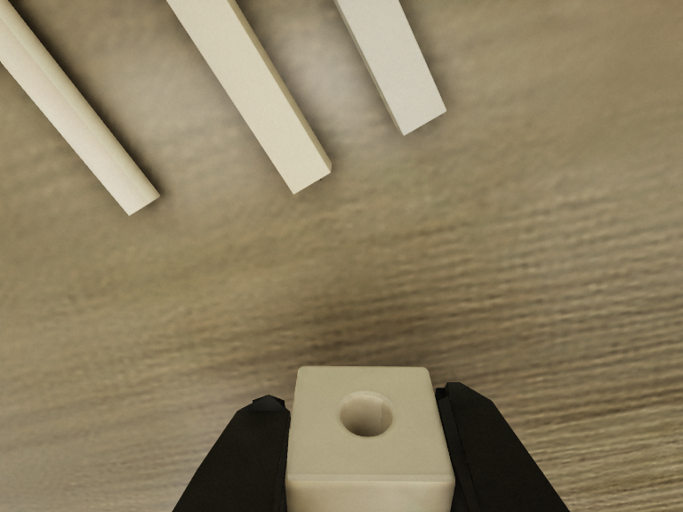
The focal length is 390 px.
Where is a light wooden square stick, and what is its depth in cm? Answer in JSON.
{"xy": [216, 32], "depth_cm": 7.3}
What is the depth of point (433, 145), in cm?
9.2
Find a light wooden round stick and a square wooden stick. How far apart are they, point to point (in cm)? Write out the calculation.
Light wooden round stick: at (56, 98), depth ≈ 8.1 cm
Square wooden stick: at (383, 62), depth ≈ 7.6 cm
Difference across the image ≈ 6.7 cm
Depth difference = 8.1 - 7.6 = 0.5 cm
Distance = √(difference across the image² + depth difference²) = √(6.7² + 0.5²) = 6.7 cm
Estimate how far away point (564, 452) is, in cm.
13.4
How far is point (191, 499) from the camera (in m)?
0.06
